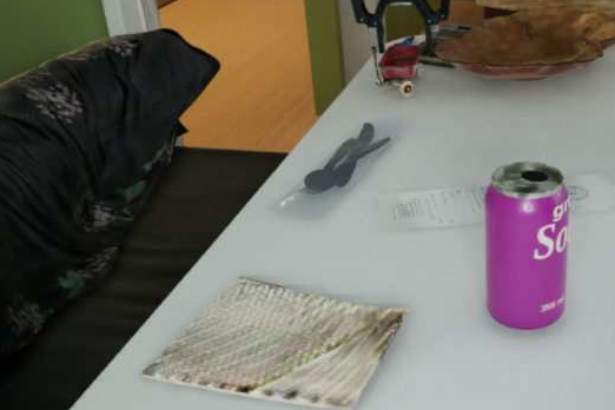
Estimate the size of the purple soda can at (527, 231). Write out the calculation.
Real span ≈ 13.1 cm
Edge pixels: (527, 162), (527, 330)
Apparent span = 330 − 162 = 168 px
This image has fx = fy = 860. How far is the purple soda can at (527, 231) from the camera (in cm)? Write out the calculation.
Distance = focal length × real span ÷ apparent span = 860 × 13.1 ÷ 168 = 67.1 cm
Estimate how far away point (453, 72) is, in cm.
125.9
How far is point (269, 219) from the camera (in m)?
0.863
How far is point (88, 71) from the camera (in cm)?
133.3
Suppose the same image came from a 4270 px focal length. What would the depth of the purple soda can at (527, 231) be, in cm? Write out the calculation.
Distance = focal length × real span ÷ apparent span = 4270 × 13.1 ÷ 168 = 333.0 cm
